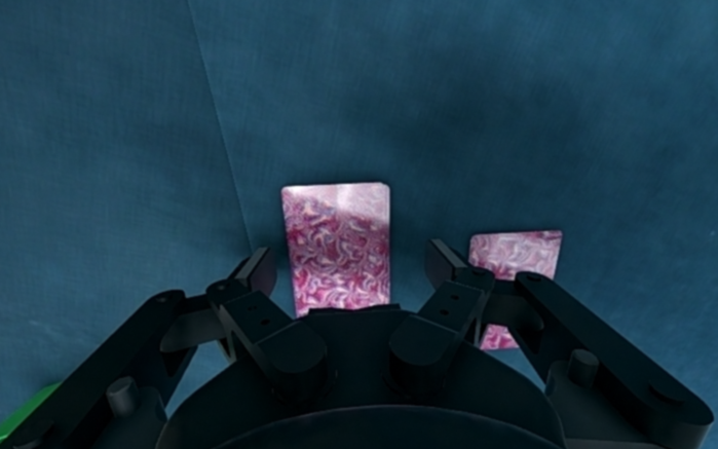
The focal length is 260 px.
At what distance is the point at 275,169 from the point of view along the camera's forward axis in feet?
0.46

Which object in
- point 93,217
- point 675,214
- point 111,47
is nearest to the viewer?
point 111,47

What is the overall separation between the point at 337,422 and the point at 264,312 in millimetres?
56

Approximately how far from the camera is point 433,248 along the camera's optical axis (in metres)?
0.14

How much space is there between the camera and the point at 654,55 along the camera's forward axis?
0.14 m

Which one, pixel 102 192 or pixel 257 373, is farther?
pixel 102 192

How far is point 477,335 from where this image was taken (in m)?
0.09

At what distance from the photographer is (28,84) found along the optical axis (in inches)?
4.76

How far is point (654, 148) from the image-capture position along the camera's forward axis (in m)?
0.15

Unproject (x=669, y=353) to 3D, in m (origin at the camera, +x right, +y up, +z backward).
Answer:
(0.230, -0.096, -0.200)

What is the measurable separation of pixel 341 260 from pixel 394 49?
114mm

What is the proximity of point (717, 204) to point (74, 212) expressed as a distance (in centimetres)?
37.7

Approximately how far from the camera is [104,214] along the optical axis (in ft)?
0.47

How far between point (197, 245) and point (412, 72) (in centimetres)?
15.1

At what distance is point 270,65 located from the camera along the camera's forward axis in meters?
0.13

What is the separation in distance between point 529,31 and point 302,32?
0.11m

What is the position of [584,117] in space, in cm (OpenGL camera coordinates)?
(12.2, 5.8, -14.3)

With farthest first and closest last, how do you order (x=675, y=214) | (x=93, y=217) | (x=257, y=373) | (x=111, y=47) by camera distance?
1. (x=675, y=214)
2. (x=93, y=217)
3. (x=111, y=47)
4. (x=257, y=373)

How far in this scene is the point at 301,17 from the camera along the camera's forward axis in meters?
0.12

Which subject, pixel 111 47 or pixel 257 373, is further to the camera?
pixel 111 47

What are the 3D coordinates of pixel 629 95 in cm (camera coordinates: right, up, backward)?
(14.3, 6.9, -14.1)

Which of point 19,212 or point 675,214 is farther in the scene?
point 675,214

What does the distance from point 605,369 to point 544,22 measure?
15.1 centimetres
